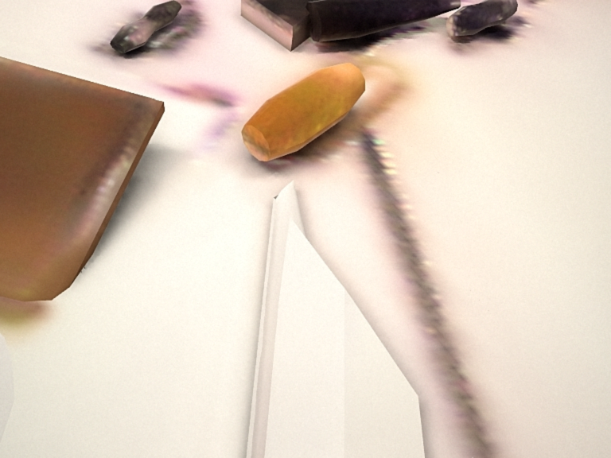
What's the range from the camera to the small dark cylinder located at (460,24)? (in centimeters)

48.1 centimeters.

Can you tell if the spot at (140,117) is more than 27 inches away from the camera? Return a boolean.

False

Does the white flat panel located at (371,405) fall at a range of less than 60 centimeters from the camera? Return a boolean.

True

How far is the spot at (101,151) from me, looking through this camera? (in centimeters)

32.7 centimeters.

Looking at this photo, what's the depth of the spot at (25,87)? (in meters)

0.341 meters.

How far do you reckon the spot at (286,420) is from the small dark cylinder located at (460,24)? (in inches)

15.5 inches.

